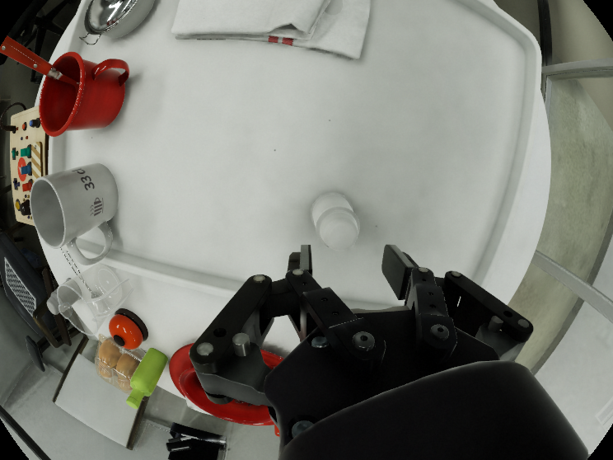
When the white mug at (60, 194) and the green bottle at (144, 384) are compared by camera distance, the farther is the green bottle.
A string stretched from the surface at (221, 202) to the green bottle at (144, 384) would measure 310 mm.
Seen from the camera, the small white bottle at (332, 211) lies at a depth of 211 mm.
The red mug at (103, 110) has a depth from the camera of 185 mm.
